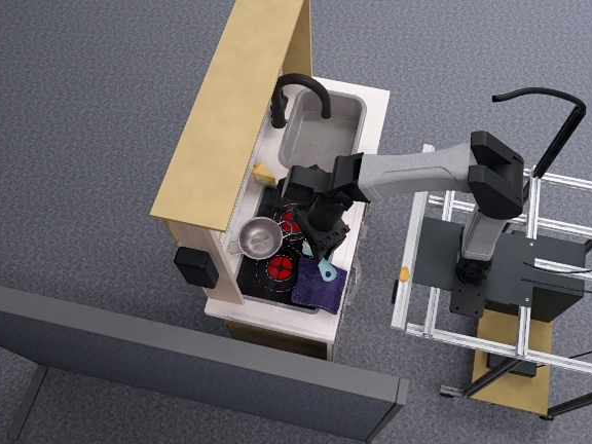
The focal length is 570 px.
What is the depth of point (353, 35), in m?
2.368
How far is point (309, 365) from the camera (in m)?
0.964
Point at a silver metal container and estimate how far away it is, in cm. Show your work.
Location: (259, 239)
Edges: (256, 258), (263, 216)
Span in the image = √((263 - 256)² + (258 - 216)²) = 43 px
Physical span ≈ 9.4 cm
Distance from the camera = focal length · physical span / span in the image = 570 · 9.4 / 43 = 124.6 cm
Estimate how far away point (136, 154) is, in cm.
210.6
